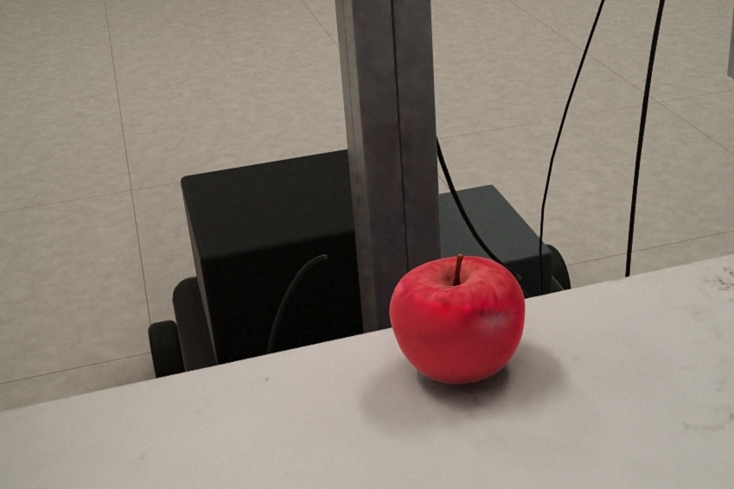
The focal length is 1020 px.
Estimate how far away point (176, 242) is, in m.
1.875
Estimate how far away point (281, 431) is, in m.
0.559
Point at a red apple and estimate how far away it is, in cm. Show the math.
Pixel: (475, 302)
Opposite edges: (395, 336), (524, 303)
Size in pixels = √((524 - 395)² + (336 - 303)²) = 133 px
True size ≈ 7.5 cm
Distance = focal length · true size / size in pixels = 1020 · 7.5 / 133 = 57.5 cm
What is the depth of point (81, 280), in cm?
176.7
